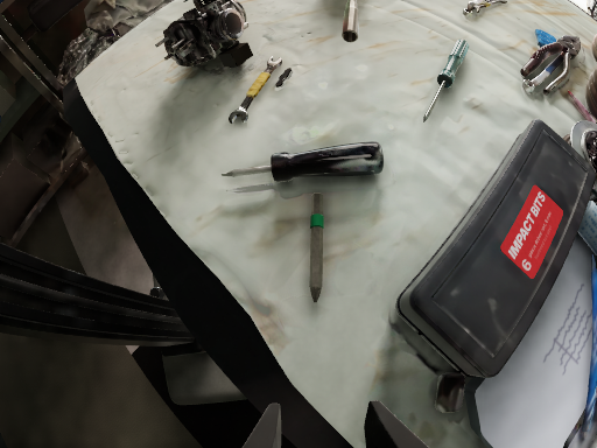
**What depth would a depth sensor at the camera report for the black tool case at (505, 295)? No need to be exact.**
Depth: 15 cm.

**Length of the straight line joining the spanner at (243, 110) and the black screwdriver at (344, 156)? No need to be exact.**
My estimate is 12 cm.

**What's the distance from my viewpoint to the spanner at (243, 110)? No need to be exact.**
About 28 cm from the camera.

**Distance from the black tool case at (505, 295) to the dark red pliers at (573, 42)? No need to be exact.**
roughly 46 cm

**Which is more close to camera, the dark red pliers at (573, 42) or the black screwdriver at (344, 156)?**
The black screwdriver is closest.

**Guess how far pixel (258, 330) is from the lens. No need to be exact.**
Approximately 21 cm.

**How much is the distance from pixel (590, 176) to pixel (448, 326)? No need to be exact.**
roughly 18 cm

